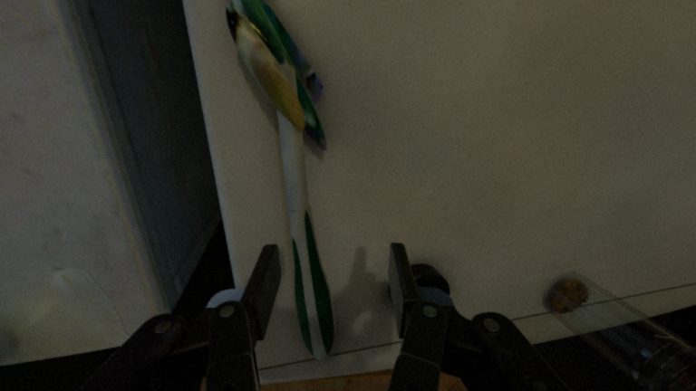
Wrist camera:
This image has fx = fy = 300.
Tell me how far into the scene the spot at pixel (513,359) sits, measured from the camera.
8.5 centimetres
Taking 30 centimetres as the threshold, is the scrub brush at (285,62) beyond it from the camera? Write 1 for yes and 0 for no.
0
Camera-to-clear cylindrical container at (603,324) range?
23.9 centimetres
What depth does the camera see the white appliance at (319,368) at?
26.4 centimetres
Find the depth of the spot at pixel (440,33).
19.1 centimetres
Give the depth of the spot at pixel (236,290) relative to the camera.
11.7 centimetres
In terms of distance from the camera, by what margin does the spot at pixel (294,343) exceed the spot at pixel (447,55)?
5.2 centimetres
